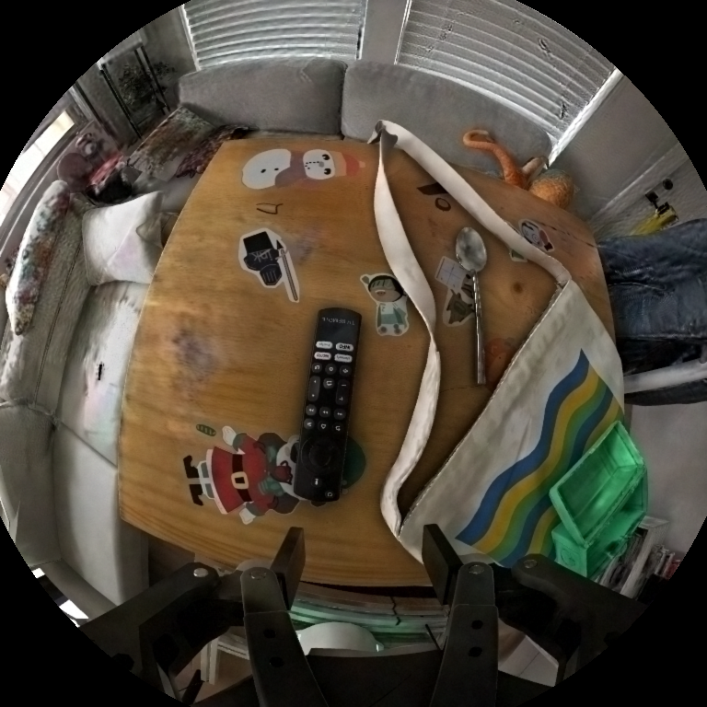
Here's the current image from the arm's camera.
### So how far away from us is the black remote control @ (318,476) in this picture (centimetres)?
18.7

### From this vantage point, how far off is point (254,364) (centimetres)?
21.6

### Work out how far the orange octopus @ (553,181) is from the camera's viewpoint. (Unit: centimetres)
63.3

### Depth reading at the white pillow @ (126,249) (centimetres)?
71.7

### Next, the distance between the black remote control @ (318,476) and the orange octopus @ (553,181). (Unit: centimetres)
112.5

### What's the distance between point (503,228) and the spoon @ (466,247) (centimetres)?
5.1

